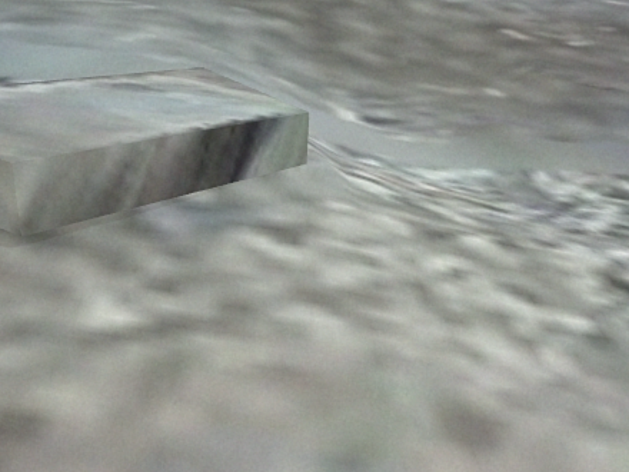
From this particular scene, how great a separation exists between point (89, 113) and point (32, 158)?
0.029 meters

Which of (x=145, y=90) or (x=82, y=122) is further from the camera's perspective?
(x=145, y=90)

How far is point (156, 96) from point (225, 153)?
2.1 cm

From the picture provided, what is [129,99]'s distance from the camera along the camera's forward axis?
17.8 cm

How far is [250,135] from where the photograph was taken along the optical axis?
179 millimetres

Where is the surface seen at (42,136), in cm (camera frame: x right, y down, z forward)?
(-4.0, -1.4, 14.7)

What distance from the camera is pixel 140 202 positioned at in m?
0.157

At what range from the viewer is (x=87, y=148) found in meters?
0.145

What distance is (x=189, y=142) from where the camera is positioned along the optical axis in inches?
6.45

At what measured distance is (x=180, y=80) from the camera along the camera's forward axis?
20.1 centimetres

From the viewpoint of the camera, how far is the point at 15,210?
136 mm

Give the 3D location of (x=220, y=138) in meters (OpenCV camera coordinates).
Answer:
(-0.016, -0.017, 0.171)

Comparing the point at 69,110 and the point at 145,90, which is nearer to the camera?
the point at 69,110

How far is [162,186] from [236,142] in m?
0.020

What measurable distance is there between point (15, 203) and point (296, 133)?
0.070 m

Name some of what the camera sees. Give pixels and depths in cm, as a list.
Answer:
- flat block (26,136): 14.5 cm

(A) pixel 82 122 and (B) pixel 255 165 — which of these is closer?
(A) pixel 82 122

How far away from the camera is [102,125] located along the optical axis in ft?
0.520
